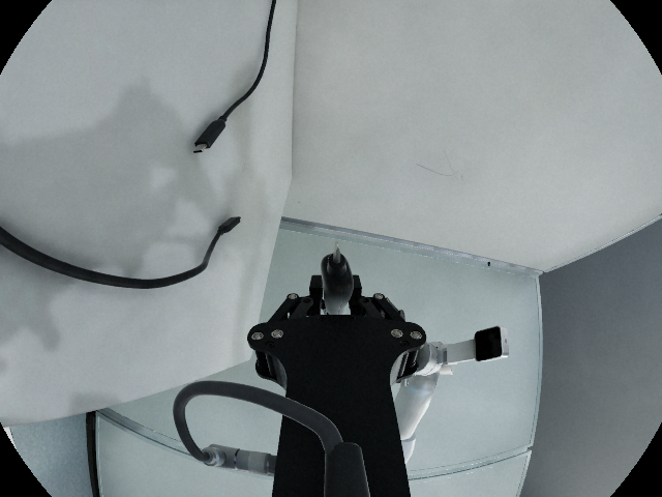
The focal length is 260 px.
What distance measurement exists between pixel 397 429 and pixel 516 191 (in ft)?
2.387

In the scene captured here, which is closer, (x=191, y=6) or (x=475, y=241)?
(x=191, y=6)

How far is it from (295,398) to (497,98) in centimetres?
52.8

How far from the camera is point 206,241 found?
0.210 metres

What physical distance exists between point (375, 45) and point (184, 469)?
4.318 feet

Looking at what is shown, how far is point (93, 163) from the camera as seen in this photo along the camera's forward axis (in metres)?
0.068

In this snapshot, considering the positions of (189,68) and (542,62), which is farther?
(542,62)

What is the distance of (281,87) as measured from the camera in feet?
1.114

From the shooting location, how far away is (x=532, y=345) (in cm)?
94.9

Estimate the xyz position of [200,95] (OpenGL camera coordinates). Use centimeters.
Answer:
(-8.8, 10.2, -13.6)

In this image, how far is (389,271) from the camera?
994 millimetres

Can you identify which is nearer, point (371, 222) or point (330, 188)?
point (330, 188)

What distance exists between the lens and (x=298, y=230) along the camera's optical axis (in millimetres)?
1003

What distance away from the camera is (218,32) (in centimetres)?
12.2

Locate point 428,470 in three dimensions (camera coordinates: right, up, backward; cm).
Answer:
(38.4, -87.2, -69.5)

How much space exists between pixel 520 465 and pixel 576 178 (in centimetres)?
132.3

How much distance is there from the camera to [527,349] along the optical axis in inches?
36.93

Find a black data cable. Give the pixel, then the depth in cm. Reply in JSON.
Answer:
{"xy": [64, 268], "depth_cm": 5.5}
